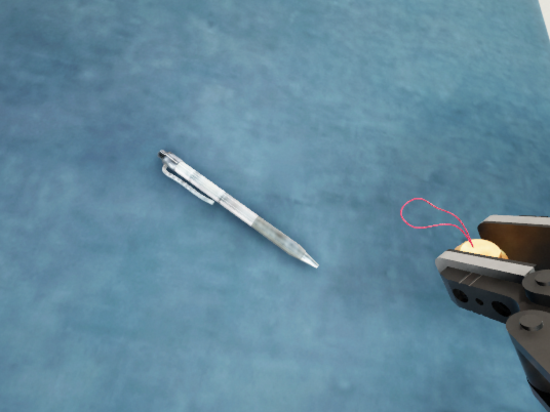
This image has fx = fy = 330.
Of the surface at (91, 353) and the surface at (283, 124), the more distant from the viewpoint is the surface at (283, 124).
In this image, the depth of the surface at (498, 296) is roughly 0.114 meters.
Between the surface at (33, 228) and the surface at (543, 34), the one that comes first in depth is the surface at (33, 228).
